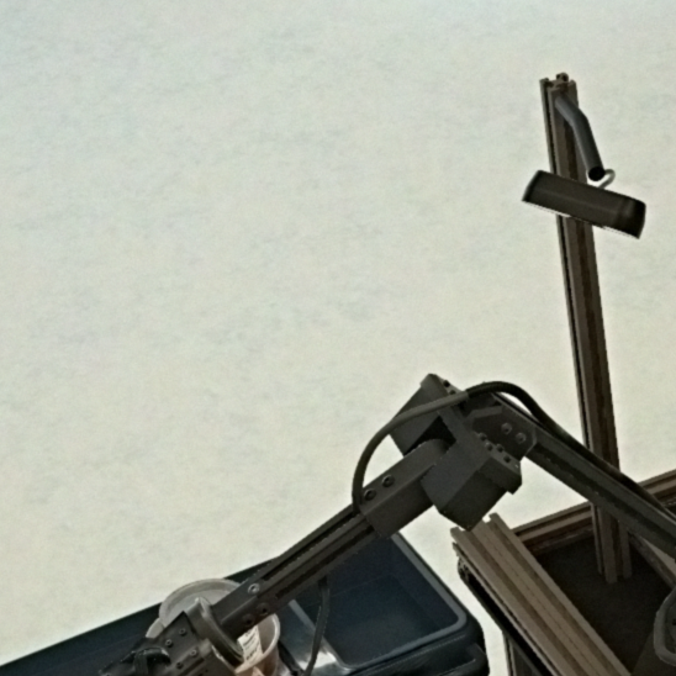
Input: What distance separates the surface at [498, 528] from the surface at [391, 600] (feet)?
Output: 0.4
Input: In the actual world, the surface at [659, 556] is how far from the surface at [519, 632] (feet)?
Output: 0.4
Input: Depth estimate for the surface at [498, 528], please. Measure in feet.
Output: 8.1
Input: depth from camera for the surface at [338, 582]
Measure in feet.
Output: 7.9
